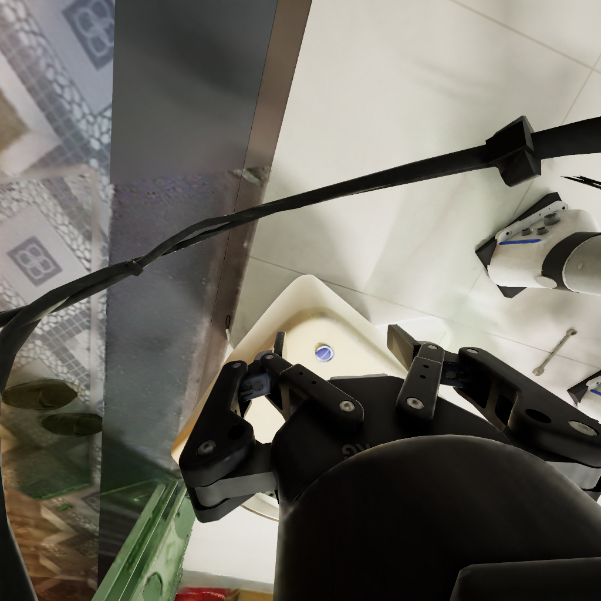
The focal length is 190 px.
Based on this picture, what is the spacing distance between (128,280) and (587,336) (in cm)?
135.0

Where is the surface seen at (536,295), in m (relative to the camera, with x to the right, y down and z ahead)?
(0.669, -0.014, 0.542)

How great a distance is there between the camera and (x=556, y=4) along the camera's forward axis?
379mm

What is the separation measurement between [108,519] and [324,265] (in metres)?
1.33

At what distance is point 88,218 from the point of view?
53.3 centimetres

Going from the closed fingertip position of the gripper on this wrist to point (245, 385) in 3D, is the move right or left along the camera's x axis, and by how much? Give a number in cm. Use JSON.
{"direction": "left", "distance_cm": 6.1}

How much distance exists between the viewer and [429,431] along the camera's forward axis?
68mm

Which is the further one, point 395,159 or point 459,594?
point 395,159

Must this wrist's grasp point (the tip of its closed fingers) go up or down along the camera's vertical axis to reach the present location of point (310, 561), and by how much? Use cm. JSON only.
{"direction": "down", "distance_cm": 1.6}

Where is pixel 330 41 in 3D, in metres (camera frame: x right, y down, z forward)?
(0.062, -0.529, 0.390)

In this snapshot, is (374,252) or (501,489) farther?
(374,252)

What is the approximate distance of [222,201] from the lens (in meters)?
0.47

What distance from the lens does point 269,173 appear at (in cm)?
45.7

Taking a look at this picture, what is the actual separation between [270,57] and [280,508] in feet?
2.19

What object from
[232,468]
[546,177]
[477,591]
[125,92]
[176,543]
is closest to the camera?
[477,591]

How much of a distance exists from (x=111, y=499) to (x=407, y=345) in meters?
1.27

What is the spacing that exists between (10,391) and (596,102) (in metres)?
1.84

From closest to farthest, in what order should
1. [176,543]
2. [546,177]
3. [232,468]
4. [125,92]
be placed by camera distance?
1. [232,468]
2. [125,92]
3. [546,177]
4. [176,543]

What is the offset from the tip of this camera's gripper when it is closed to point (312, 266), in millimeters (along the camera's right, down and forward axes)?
(2, -120, 339)

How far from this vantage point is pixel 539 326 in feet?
1.86

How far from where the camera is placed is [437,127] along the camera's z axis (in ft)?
1.42

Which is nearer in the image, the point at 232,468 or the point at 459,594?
the point at 459,594

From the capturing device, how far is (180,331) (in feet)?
1.84

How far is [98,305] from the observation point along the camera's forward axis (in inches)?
23.67

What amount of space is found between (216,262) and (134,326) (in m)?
0.32

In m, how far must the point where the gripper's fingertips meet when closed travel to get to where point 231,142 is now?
0.51

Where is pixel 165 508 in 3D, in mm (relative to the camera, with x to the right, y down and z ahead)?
(-496, 767, 703)
